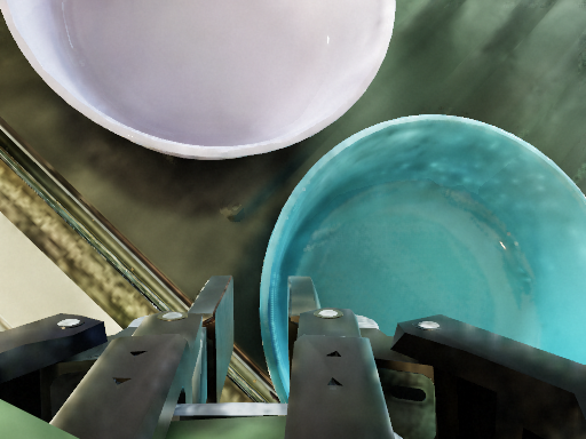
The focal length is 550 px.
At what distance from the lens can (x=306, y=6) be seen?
8.15 inches

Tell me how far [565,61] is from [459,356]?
0.193 m

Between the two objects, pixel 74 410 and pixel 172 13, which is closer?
pixel 74 410

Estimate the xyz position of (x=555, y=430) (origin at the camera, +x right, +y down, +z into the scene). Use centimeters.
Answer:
(3.7, 3.0, 7.7)

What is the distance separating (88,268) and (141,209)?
0.025 metres

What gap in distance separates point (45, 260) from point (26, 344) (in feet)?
1.136

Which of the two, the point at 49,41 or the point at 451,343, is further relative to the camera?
the point at 49,41

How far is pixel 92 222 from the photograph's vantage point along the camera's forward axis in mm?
354

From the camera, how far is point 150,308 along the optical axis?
0.591 feet

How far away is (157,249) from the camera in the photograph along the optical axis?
184 mm

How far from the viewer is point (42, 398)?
101 millimetres

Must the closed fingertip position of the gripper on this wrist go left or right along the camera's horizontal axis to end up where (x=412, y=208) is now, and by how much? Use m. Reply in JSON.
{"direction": "right", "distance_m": 0.052}

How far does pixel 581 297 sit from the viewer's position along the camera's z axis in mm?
184

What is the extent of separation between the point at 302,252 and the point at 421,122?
57 mm

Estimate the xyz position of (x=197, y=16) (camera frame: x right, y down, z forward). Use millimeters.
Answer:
(-34, -73, 199)

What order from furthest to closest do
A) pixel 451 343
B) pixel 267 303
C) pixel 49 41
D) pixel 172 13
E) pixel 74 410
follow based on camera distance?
pixel 172 13 > pixel 49 41 > pixel 267 303 > pixel 451 343 > pixel 74 410

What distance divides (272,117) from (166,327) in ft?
0.361

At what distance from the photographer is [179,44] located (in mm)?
195

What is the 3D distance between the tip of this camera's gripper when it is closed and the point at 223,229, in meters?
0.045

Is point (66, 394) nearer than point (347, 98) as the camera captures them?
Yes

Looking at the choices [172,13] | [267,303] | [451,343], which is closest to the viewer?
[451,343]

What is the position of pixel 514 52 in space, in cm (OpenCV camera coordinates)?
(9.3, -7.1, 23.3)

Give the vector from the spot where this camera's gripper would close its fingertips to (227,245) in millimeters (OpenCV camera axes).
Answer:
(-14, -17, 34)

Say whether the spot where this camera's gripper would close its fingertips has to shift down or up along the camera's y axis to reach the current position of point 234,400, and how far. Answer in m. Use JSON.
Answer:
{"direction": "down", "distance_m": 0.033}

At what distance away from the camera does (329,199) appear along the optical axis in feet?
0.617

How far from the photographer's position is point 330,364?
0.076 metres

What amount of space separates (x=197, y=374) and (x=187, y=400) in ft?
0.079
